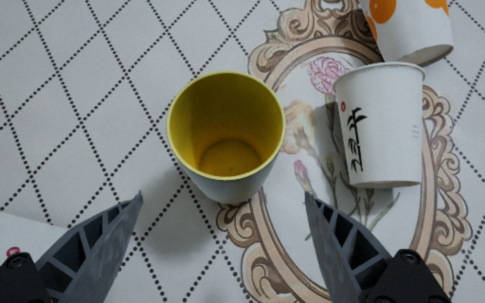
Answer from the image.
(1) In this wrist-cam shot, is the white paper cup at pixel <388, 111> on the left or the right side of the fingers?
Solution: right
(2) Shift needed to aim at the spot at <240, 27>, excluding any forward motion?
Solution: 0.007 metres right, 0.043 metres up
(3) Check: the spot at <374, 23> lies to the left of the end effector? Reply YES or NO.
Solution: NO
(4) Is the spot at <89, 55> leftward or rightward of the gripper?
Solution: left
(5) Along the gripper's pointing direction, would the spot at <240, 27> lie beyond a 0.41 metres advance? Reply YES or NO.
Solution: NO
(6) If the end effector travels 0.04 metres straight along where it's pointed, does it stop short of the white paper cup at pixel <388, 111>? Reply YES or NO.
Solution: YES
